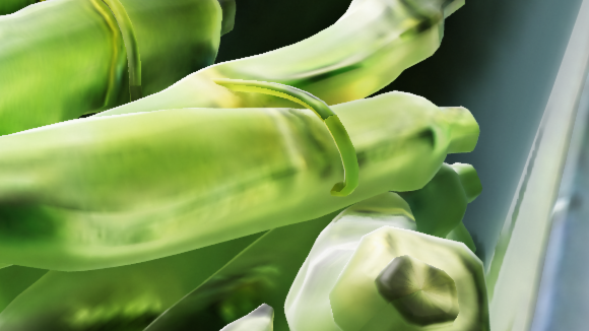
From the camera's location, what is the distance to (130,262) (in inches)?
21.61

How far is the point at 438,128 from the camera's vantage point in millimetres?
577

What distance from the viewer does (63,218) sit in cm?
53.5

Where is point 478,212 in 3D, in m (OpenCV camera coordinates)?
(0.033, 0.008, 0.635)

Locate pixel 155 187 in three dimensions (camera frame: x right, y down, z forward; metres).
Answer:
(-0.021, 0.003, 0.546)

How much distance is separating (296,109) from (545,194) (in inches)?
2.79

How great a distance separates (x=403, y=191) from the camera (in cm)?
59.8

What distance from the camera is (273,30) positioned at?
64.4 centimetres

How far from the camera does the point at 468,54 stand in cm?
63.7

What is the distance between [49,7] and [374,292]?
4.78 inches

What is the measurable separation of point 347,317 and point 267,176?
0.07 meters

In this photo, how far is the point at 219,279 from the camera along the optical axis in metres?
0.57

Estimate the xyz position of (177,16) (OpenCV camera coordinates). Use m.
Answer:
(-0.020, -0.026, 0.614)

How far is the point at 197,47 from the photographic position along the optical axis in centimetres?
62.0

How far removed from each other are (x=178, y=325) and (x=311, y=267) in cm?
3.2

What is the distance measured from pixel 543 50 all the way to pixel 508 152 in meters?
0.02

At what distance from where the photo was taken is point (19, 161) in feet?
1.76

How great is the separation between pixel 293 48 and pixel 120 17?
0.103 ft
